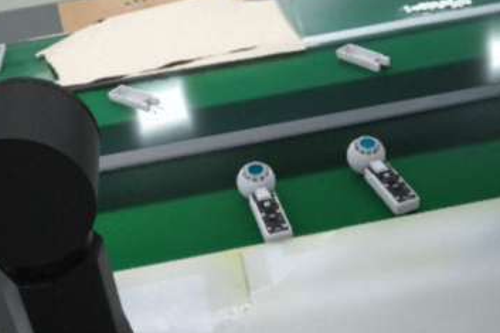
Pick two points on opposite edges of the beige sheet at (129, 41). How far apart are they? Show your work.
Physical size ≈ 62.6 cm
Edge pixels: (36, 57), (294, 14)
Apparent size = √((294 − 36)² + (57 − 14)²) = 262 px
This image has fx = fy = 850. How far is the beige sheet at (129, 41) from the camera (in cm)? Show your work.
Distance = focal length × physical size / apparent size = 850 × 62.6 / 262 = 203.1 cm
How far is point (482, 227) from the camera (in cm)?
132.0
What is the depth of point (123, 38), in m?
2.043
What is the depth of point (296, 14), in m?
2.050
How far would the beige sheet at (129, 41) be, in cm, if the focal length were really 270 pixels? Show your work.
Distance = focal length × physical size / apparent size = 270 × 62.6 / 262 = 64.5 cm
